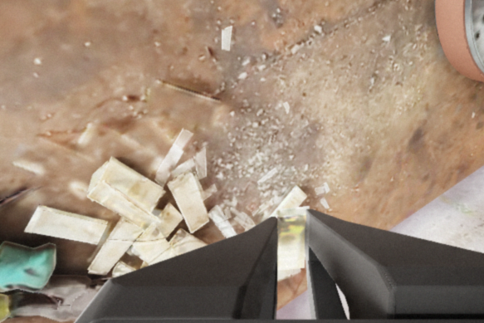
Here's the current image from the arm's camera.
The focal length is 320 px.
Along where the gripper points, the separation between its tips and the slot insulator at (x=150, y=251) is 7 cm.
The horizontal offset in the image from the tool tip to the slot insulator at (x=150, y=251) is 8 cm left.
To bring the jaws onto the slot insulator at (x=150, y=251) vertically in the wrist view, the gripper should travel 5 cm down.
